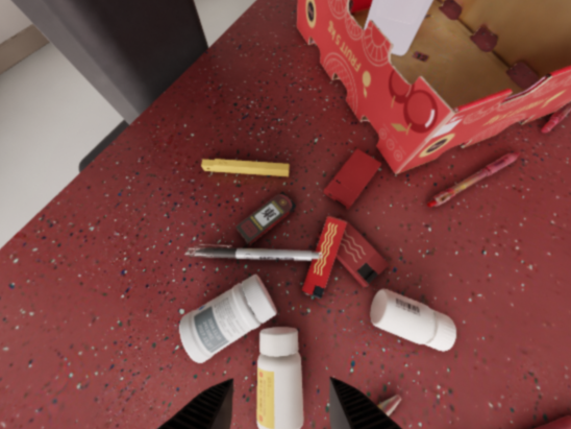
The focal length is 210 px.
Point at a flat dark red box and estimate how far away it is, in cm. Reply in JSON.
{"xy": [351, 244], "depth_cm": 21.4}
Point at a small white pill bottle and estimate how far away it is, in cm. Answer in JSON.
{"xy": [410, 313], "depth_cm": 17.2}
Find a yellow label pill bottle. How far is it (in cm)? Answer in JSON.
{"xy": [279, 374], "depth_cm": 15.6}
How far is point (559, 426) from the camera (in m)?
0.169
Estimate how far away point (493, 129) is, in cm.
24.2
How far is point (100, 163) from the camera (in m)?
0.256
